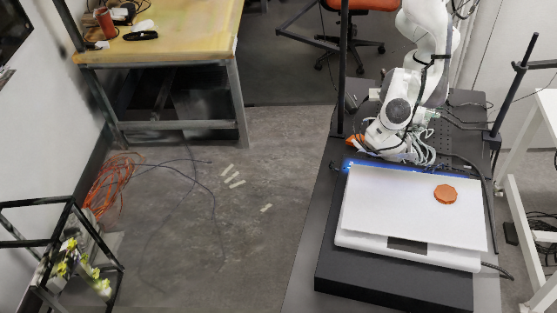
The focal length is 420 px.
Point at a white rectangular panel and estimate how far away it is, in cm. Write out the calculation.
Position in the image: (392, 207)
Edge pixels: (342, 202), (485, 228)
Span in the image = √((485 - 342)² + (228 - 202)²) = 145 px
True span ≈ 40.8 cm
Distance from the camera = focal length · true span / span in the image = 420 · 40.8 / 145 = 118.2 cm
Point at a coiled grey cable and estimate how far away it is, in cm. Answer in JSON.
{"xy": [416, 161], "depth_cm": 150.4}
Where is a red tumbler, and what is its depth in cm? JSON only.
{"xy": [104, 16], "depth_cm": 227.8}
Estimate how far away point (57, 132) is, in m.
2.300
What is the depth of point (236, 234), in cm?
234.5
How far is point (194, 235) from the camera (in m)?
2.360
